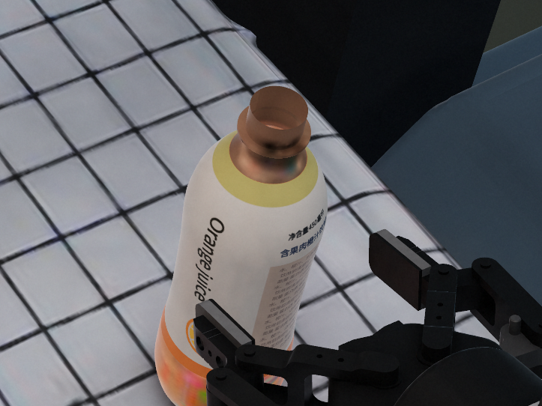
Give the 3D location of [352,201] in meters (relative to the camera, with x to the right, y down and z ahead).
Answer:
(0.044, -0.001, 1.109)

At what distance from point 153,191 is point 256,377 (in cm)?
26.9

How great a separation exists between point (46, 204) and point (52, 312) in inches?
2.82

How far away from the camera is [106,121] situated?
1.12 m

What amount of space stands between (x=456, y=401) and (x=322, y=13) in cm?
60.2

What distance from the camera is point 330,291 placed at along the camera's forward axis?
106.6 cm

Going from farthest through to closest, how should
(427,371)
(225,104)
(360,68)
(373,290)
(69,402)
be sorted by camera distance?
(360,68) > (225,104) > (373,290) > (69,402) > (427,371)

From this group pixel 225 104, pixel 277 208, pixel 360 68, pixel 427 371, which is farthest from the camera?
pixel 360 68

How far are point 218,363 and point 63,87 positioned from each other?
317mm

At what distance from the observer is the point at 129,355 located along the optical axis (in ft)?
3.35

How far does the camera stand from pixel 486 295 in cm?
89.1

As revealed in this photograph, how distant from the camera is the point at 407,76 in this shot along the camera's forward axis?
1417 mm

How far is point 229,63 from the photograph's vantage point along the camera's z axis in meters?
1.16

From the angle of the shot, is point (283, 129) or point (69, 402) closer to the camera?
point (283, 129)

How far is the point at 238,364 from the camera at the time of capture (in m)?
0.84

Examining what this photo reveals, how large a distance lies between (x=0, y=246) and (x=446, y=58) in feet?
1.57

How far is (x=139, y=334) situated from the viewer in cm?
102.9

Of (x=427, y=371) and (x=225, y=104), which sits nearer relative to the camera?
(x=427, y=371)

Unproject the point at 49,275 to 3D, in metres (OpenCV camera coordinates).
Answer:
(-0.114, 0.037, 1.044)

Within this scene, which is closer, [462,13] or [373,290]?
[373,290]

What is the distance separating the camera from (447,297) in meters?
0.86

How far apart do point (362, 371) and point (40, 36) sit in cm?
40.6

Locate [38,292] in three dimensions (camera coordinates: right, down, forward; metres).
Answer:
(-0.119, 0.046, 1.036)
